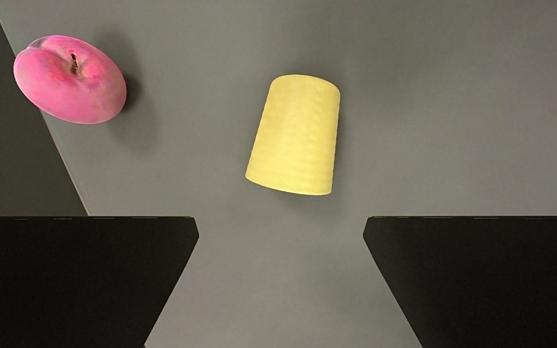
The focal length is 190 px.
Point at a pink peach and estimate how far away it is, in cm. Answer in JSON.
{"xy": [59, 76], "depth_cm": 16.1}
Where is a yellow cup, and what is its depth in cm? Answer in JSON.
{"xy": [290, 138], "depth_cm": 13.3}
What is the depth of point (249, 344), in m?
0.29
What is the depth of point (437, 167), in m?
0.18
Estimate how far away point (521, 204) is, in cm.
17.0
